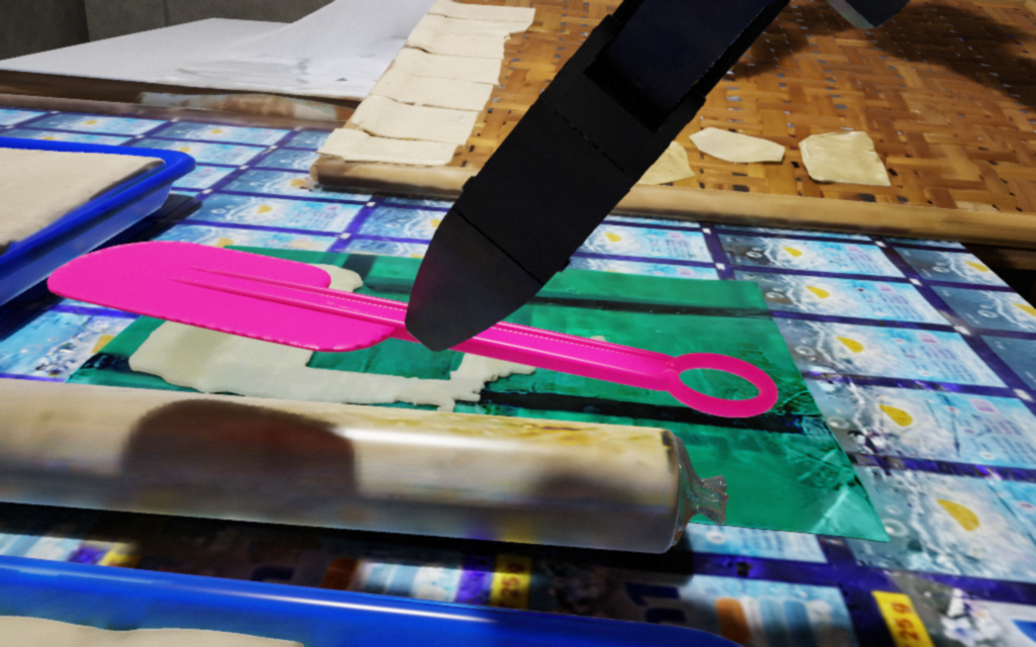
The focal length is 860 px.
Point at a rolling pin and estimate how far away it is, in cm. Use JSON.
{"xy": [173, 439], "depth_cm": 28.4}
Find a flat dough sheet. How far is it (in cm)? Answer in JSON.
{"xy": [832, 153], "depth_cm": 74.5}
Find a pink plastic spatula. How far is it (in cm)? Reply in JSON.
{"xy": [346, 322], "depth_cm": 23.5}
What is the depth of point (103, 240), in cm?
54.4
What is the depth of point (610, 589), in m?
0.285
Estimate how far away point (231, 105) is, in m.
0.903
